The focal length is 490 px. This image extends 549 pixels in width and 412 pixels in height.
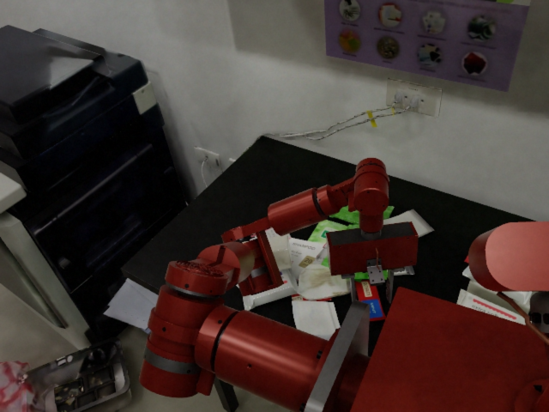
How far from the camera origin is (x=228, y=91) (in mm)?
1473

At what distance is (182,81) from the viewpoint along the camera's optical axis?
1567mm

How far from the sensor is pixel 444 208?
1207 millimetres

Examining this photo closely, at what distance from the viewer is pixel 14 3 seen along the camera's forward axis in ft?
6.068

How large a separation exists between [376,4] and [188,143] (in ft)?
3.045

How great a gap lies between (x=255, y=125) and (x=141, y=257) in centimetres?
54.9

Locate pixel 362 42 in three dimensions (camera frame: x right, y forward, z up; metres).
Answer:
(0.199, 1.111, 0.370)

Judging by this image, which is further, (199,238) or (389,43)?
(199,238)

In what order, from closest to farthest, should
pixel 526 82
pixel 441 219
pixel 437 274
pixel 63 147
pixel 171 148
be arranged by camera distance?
pixel 526 82
pixel 437 274
pixel 441 219
pixel 63 147
pixel 171 148

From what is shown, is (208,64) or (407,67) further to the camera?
(208,64)

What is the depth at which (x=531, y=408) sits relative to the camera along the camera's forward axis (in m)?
0.384

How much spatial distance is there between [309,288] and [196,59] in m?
0.799

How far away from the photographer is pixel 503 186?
3.733 ft

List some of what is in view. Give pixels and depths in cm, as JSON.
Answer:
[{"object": "rectangular container", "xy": [43, 400], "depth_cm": 173.9}, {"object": "white paper sheet", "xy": [136, 321], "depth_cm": 164.6}]

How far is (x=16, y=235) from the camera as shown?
4.515 feet

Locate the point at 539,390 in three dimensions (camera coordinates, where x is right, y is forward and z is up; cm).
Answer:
(21.2, 39.2, -14.7)

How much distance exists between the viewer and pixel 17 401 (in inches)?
66.09

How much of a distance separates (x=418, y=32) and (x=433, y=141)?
26.7 centimetres
